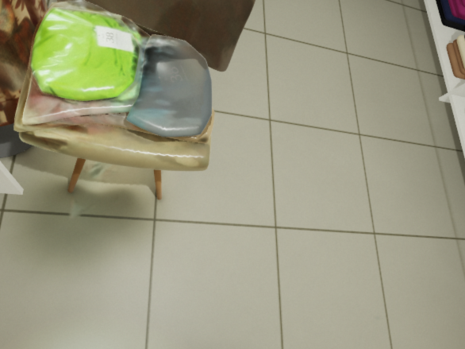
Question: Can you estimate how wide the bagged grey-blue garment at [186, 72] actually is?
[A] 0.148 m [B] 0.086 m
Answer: [A]

